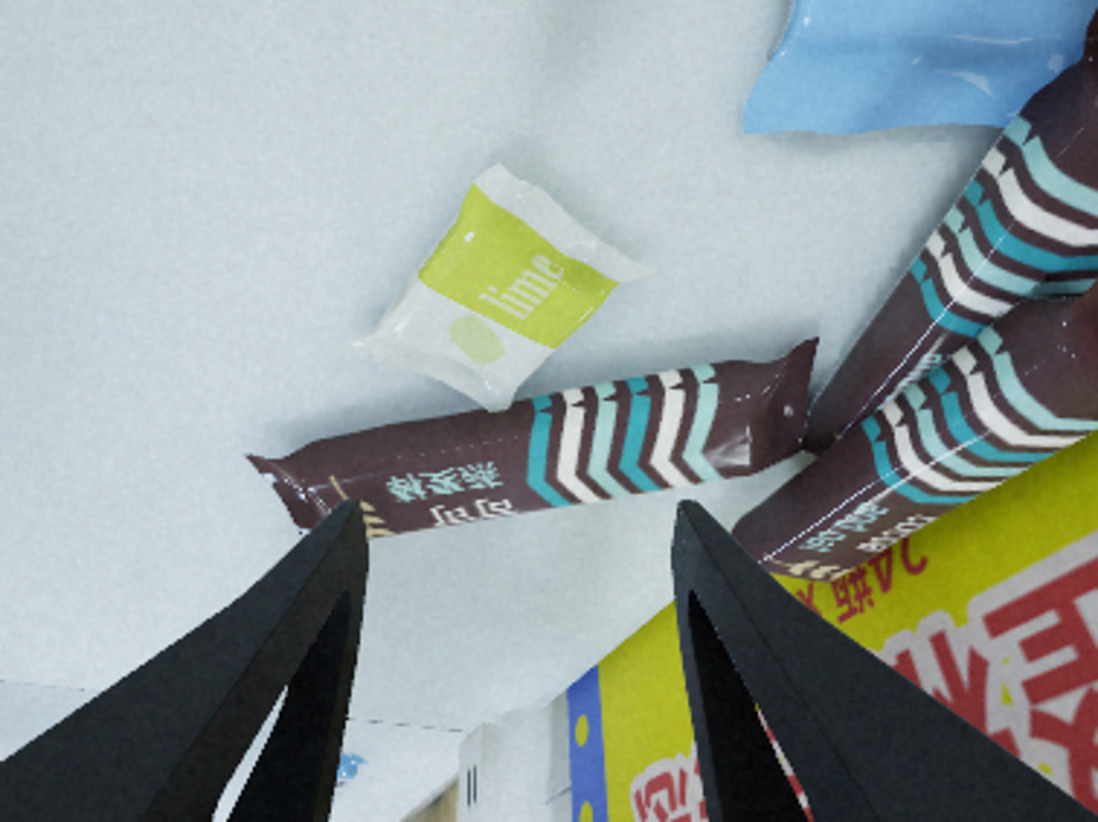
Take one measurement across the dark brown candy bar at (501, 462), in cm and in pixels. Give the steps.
Physical span ≈ 14.1 cm
Edge pixels: (285, 506), (806, 401)
Apparent span = √((806 - 285)² + (506 - 401)²) = 531 px
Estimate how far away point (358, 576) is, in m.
0.13
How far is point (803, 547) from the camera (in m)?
0.19
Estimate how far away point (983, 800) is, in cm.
6.3
